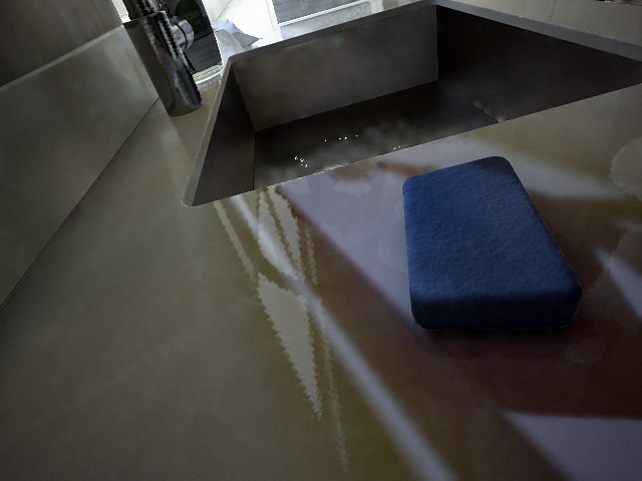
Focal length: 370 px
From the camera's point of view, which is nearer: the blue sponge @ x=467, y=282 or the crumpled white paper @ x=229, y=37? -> The blue sponge
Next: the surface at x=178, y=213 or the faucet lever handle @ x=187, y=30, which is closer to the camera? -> The surface at x=178, y=213
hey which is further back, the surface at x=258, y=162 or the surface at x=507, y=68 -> The surface at x=258, y=162
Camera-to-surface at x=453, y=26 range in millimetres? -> 670 mm
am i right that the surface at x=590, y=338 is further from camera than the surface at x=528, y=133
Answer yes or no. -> No
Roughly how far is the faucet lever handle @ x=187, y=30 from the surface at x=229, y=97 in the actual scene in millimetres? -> 132 mm
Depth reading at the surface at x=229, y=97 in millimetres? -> 629 mm
